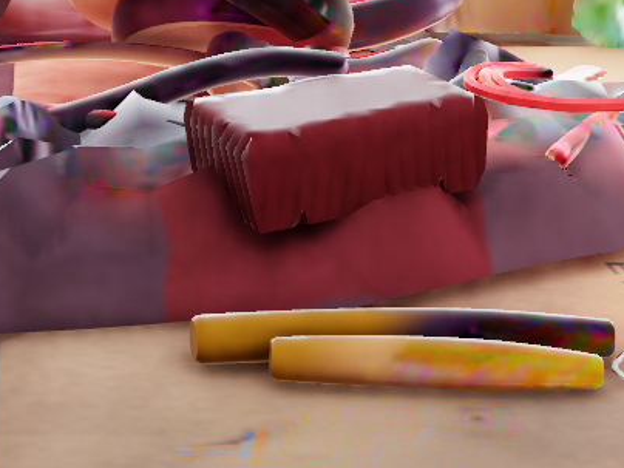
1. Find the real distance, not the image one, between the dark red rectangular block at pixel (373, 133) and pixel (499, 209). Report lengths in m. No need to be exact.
0.07
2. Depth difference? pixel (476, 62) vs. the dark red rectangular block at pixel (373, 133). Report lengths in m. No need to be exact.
0.16
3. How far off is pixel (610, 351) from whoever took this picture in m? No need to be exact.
0.63
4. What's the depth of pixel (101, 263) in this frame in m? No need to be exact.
0.65
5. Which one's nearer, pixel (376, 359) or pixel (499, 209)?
pixel (376, 359)
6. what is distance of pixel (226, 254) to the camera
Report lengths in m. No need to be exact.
0.66
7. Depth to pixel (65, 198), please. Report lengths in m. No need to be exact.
0.67
